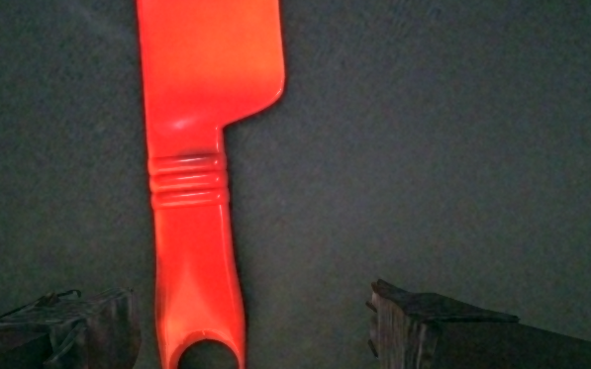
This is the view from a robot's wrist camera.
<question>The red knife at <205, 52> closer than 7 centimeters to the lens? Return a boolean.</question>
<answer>False</answer>
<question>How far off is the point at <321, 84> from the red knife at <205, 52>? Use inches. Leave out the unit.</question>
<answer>1.3</answer>
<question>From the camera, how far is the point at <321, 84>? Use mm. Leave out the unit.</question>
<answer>135</answer>
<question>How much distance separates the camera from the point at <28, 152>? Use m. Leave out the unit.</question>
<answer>0.131</answer>
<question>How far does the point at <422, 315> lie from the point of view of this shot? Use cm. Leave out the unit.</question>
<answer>6.9</answer>
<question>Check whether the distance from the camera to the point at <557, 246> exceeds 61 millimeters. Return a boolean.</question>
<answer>True</answer>
